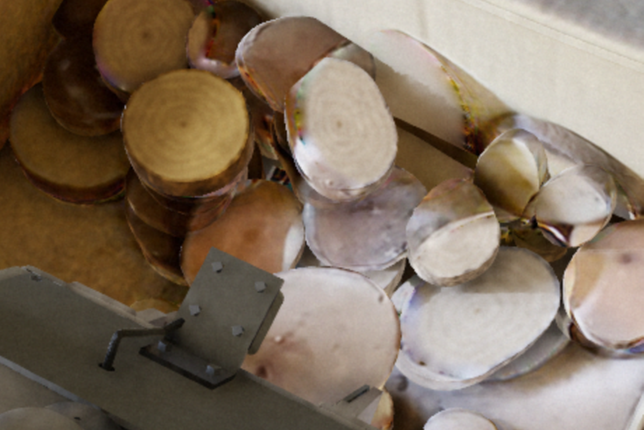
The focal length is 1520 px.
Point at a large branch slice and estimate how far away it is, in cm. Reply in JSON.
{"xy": [189, 132], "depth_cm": 72.9}
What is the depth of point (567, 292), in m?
0.727
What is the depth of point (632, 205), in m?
0.740
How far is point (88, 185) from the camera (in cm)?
77.7
